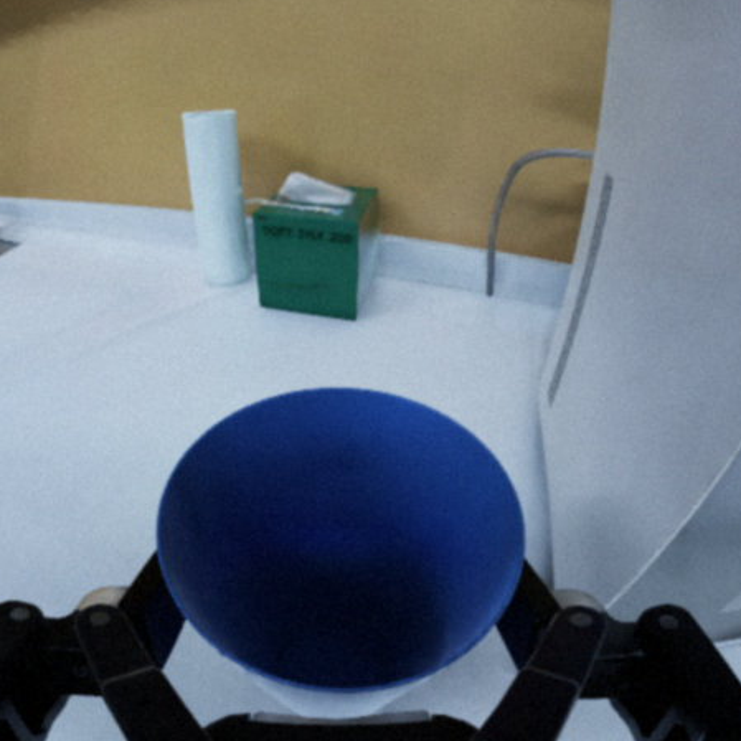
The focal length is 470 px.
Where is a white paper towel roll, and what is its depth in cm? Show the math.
Location: (223, 240)
Opposite edges: (191, 201), (242, 196)
Apparent span = sqrt((242 - 191)**2 + (201 - 196)**2) = 51 px
Real span ~ 6.2 cm
Distance from the camera = focal length * real span / apparent span = 470 * 6.2 / 51 = 57.1 cm
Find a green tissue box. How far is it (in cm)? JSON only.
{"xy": [319, 251], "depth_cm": 48.1}
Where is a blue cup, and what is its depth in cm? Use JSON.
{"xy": [423, 538], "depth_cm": 14.9}
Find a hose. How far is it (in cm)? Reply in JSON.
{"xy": [492, 273], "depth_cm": 53.7}
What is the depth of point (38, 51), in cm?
64.2
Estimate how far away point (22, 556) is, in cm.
24.3
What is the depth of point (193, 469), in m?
0.116
